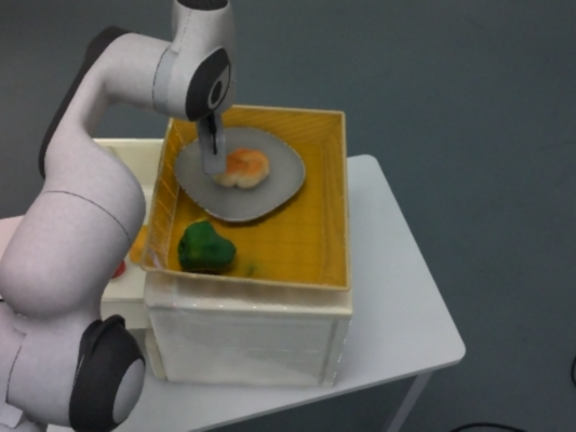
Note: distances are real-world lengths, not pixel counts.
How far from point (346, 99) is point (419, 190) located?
23.35 inches

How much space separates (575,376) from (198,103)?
6.102 ft

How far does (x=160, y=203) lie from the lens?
107.7cm

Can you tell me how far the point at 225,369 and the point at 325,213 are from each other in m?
0.375

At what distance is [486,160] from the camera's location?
8.913 feet

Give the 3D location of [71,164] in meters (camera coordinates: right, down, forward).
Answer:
(-0.229, -0.054, 0.674)

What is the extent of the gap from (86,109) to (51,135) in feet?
0.203

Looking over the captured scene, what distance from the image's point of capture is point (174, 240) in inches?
42.77

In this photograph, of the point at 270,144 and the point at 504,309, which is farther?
the point at 504,309

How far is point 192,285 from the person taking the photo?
3.441 feet

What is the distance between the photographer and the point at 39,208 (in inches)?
24.99

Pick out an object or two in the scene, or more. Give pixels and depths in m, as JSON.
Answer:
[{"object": "green bell pepper", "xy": [218, 251], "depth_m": 1.013}, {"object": "round bread", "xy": [240, 164], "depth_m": 1.142}]

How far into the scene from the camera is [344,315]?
1038 millimetres

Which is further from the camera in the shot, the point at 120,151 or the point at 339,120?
the point at 120,151

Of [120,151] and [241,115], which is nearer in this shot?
[241,115]

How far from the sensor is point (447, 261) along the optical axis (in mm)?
2393

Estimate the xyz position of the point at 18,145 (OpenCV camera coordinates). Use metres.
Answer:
(-1.114, -0.293, 2.634)

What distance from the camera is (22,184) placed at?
2.514 metres
